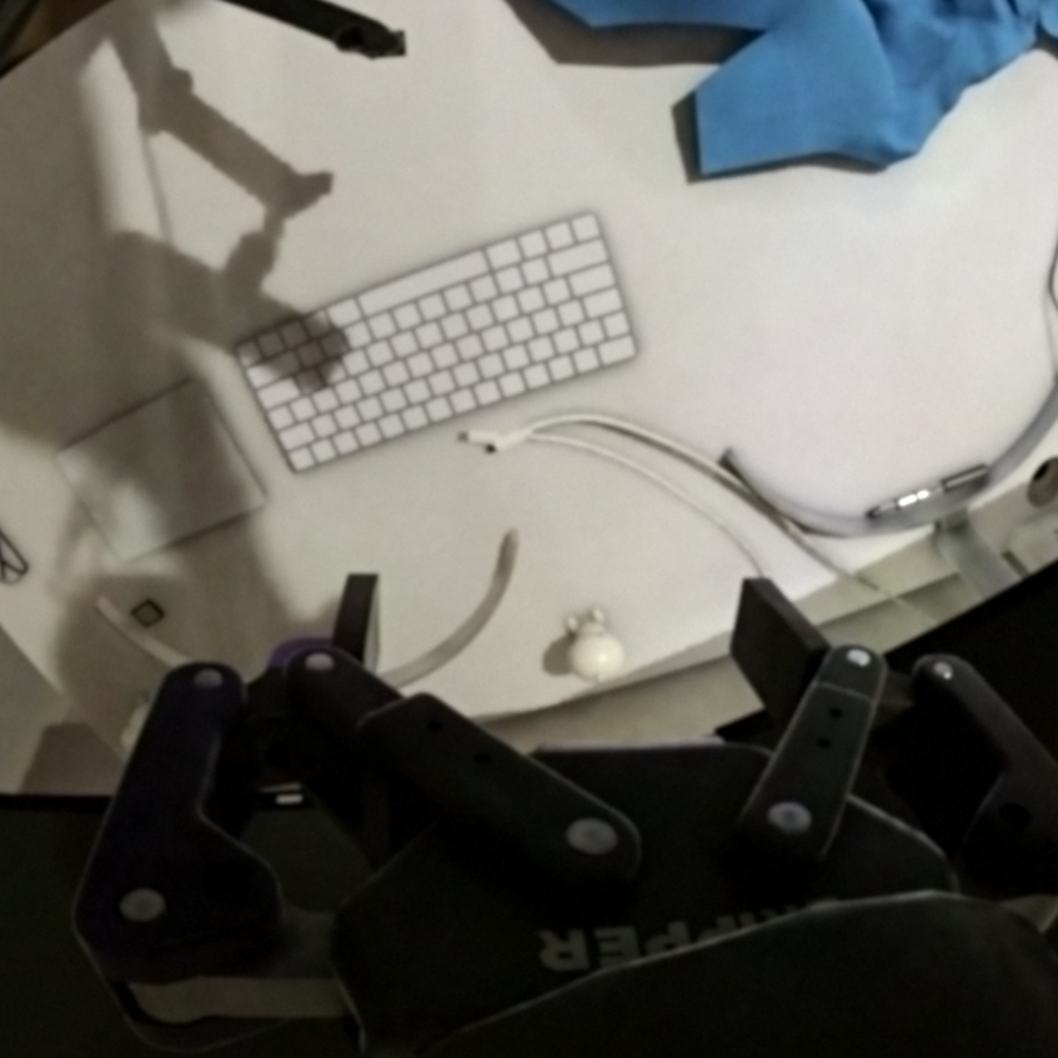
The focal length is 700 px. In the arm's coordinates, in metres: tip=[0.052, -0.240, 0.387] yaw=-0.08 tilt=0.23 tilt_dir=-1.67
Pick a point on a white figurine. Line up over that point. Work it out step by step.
White figurine: at (585, 655)
Where the gripper would land: (489, 276)
Gap right in the image ~ 0.100 m
Gap up in the image ~ -0.307 m
Image right, in the arm's axes = (cos(yaw), sin(yaw)) = (cos(-0.08), sin(-0.08)) = (0.997, -0.080)
Image up, in the arm's axes = (-sin(yaw), cos(yaw)) = (0.080, 0.997)
Move = gap right * image right + gap up * image up = 0.100 * (0.997, -0.080) + (-0.307) * (0.080, 0.997) = (0.075, -0.314) m
New position = tip + move = (0.052, -0.240) + (0.075, -0.314) = (0.127, -0.554) m
Length of the move = sqrt(0.075**2 + (-0.314)**2) = 0.323 m
Already lined up (within 0.02 m)? 0.323 >= 0.02, so no
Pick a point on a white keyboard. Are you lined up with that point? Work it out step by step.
White keyboard: at (495, 289)
Where the gripper would land: (489, 276)
Gap right in the image ~ 0.005 m
Gap up in the image ~ -0.009 m
Image right, in the arm's axes = (cos(yaw), sin(yaw)) = (cos(-0.08), sin(-0.08)) = (0.997, -0.080)
Image up, in the arm's axes = (-sin(yaw), cos(yaw)) = (0.080, 0.997)
Move = gap right * image right + gap up * image up = 0.005 * (0.997, -0.080) + (-0.009) * (0.080, 0.997) = (0.004, -0.009) m
New position = tip + move = (0.052, -0.240) + (0.004, -0.009) = (0.056, -0.249) m
Length of the move = sqrt(0.004**2 + (-0.009)**2) = 0.010 m
Lined up (within 0.02 m)? 0.010 < 0.02, so yes
